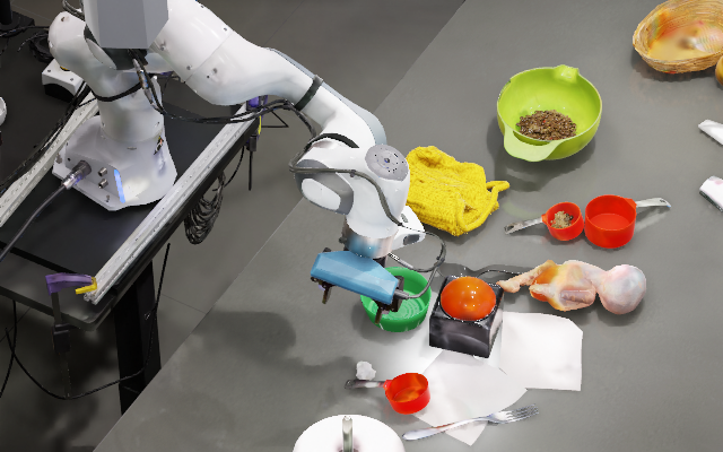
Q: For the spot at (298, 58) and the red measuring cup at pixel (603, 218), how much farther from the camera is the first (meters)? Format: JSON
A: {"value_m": 1.64}
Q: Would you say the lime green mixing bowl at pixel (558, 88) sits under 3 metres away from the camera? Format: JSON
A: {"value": false}
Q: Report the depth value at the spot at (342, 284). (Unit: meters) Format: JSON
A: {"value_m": 4.17}
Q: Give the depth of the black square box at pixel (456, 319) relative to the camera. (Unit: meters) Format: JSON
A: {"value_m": 4.37}
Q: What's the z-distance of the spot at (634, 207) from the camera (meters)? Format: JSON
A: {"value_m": 4.60}
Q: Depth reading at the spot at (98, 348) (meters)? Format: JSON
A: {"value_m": 5.66}
